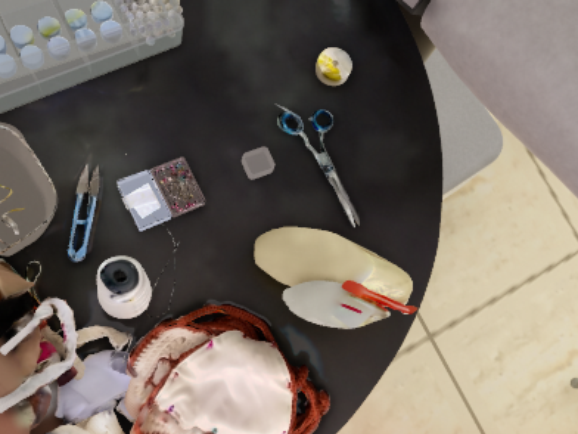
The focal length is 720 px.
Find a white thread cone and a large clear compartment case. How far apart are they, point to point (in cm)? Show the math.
White thread cone: at (133, 294), depth ~ 63.8 cm
Large clear compartment case: at (34, 89), depth ~ 72.9 cm
Offset in the image plane ~ 24.2 cm
Depth offset = 72.9 - 63.8 = 9.1 cm
Total distance = sqrt(offset in the image plane**2 + depth offset**2) = sqrt(24.2**2 + 9.1**2) = 25.9 cm
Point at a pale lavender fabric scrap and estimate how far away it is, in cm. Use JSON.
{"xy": [102, 390], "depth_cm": 69.6}
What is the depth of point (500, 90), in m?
0.45
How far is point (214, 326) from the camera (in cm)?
73.8
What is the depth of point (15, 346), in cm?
63.4
